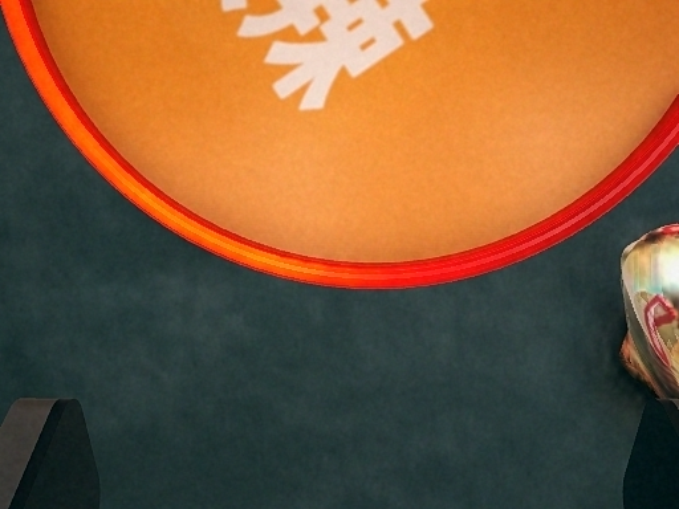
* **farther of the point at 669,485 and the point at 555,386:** The point at 555,386
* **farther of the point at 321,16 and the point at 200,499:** The point at 200,499
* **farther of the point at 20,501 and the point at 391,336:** The point at 391,336
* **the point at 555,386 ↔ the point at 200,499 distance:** 4.5 in
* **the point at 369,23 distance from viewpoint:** 4.8 in
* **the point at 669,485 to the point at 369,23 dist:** 3.1 in
